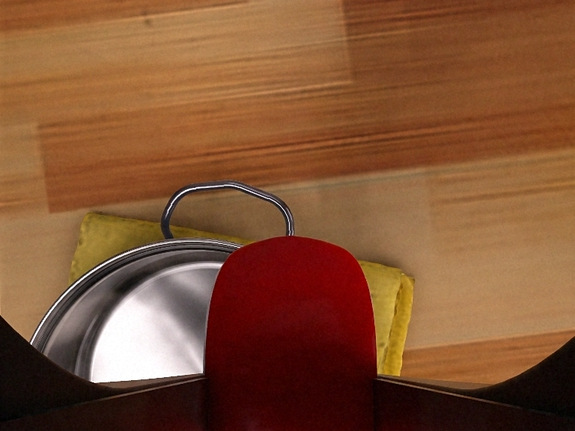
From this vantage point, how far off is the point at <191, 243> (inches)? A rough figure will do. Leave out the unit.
6

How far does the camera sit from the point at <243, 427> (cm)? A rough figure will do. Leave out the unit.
10

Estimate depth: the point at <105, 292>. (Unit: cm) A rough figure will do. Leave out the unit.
18

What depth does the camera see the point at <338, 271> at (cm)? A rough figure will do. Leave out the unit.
11

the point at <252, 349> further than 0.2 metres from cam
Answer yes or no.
No.

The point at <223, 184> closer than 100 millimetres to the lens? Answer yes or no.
No.

